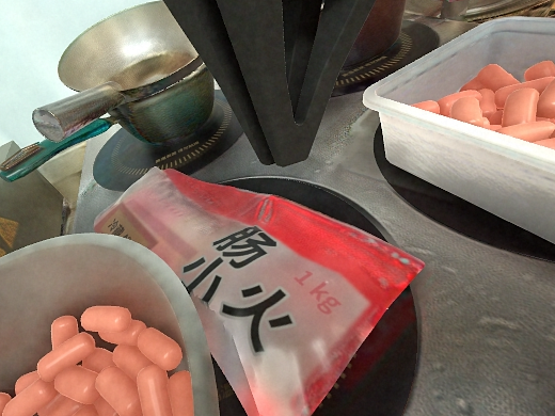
the metal wok @ 148,30 distance from lens (inches): 18.9
proximity winner the pink sausage @ 494,78 vs pixel 283,408: pixel 283,408
nearer item, pixel 236,221 vs pixel 35,252: pixel 35,252
distance between the pink sausage @ 494,78 and the metal wok @ 148,30 (inches): 19.4
pixel 303,207–the red plastic sausage bag @ 271,315 distance (inches): 4.8
range delta pixel 537,14 minus the red plastic sausage bag @ 271,315 (inches): 16.3
viewer distance to pixel 279,236 (inches): 9.2
